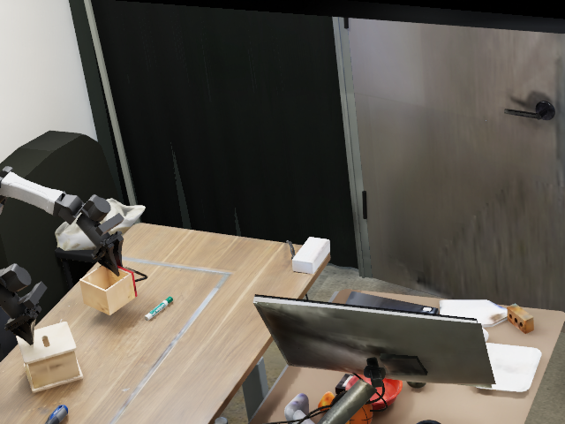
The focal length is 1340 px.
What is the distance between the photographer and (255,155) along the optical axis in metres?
5.682

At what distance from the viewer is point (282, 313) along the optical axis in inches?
136.74

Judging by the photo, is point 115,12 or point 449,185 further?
point 115,12

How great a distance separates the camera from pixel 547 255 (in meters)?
5.098

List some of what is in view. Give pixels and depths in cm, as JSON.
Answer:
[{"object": "wooden box", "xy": [46, 350], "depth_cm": 380.3}, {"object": "white box", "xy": [310, 252], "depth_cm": 421.8}, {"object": "drawer", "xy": [101, 294], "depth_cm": 400.8}, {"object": "brown block", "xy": [516, 317], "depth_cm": 402.7}]

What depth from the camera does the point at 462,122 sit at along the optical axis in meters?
5.040

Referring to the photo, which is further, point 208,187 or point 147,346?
point 208,187

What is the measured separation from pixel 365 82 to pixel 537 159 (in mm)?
756

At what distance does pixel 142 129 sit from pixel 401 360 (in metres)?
2.662

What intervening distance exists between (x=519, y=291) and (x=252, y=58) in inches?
55.81

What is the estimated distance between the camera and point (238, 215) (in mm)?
5890

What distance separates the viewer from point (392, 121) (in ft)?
17.204

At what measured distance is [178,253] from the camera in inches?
172.84

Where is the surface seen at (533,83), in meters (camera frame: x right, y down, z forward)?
(0.892, -0.456, 4.766)

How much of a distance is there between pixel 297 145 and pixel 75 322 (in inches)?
67.61

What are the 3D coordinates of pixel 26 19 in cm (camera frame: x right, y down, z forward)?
(-103.9, -78.0, 545.4)

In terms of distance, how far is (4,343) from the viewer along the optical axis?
14.366 ft

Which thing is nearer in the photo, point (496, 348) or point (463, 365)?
point (463, 365)
